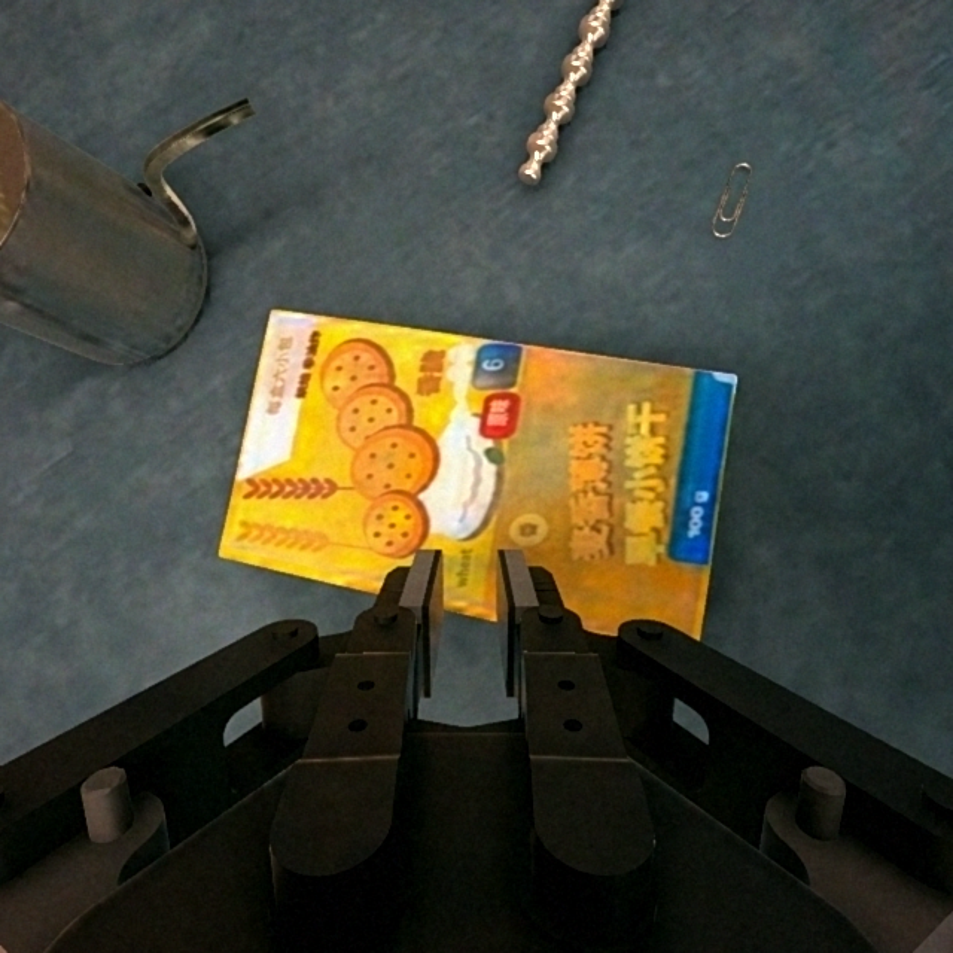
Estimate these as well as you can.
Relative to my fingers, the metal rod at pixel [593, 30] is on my right.
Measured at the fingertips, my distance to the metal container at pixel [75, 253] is 17 centimeters.
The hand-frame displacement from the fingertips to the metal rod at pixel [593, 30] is 5 centimeters to the right, 18 centimeters up and 11 centimeters forward.
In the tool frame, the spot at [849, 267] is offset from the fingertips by 13 centimeters to the right, 9 centimeters up and 7 centimeters forward.
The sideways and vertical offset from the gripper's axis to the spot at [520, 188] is 2 centimeters to the right and 12 centimeters up.
